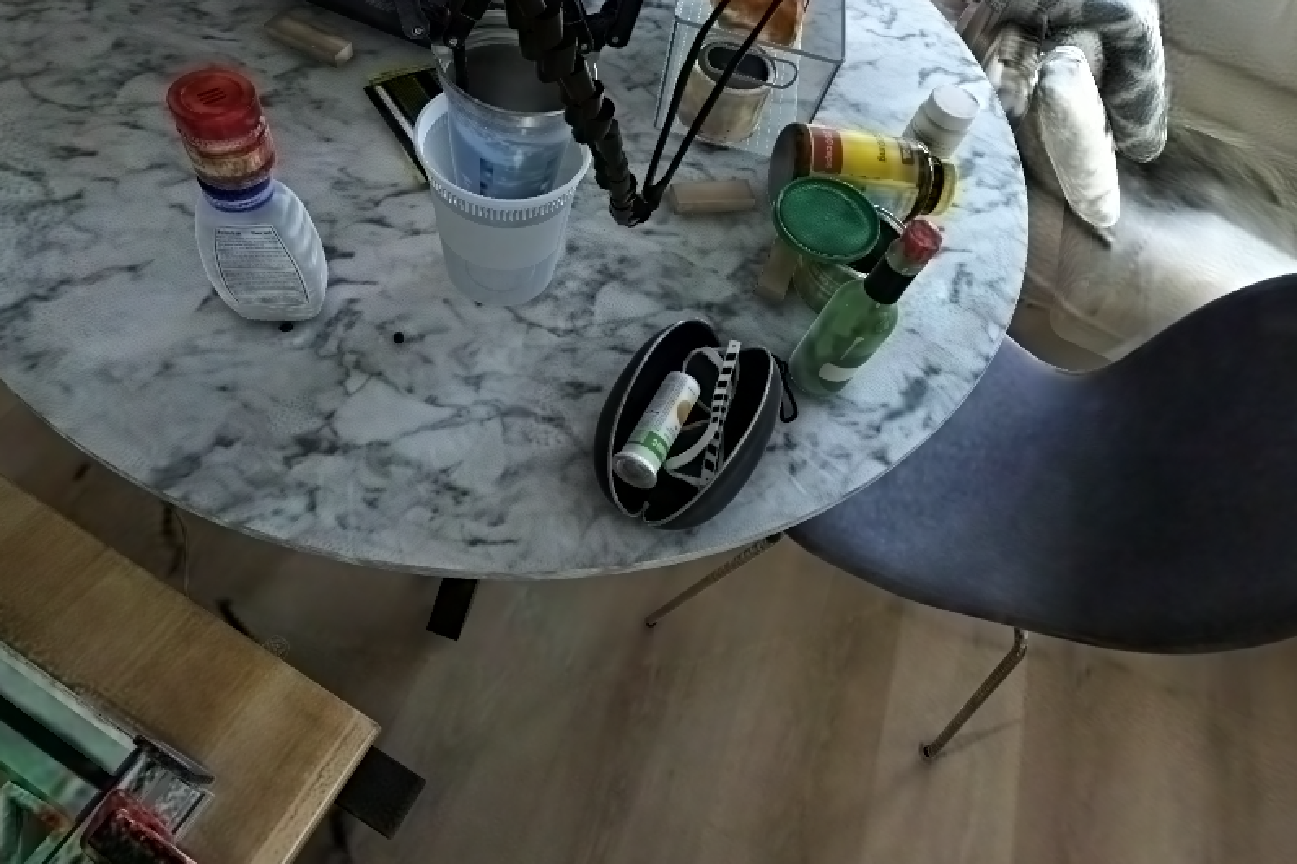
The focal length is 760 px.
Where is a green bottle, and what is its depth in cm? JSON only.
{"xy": [869, 313], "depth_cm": 51.7}
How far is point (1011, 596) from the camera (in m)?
0.865
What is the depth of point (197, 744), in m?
0.429
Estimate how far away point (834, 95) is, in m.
0.816
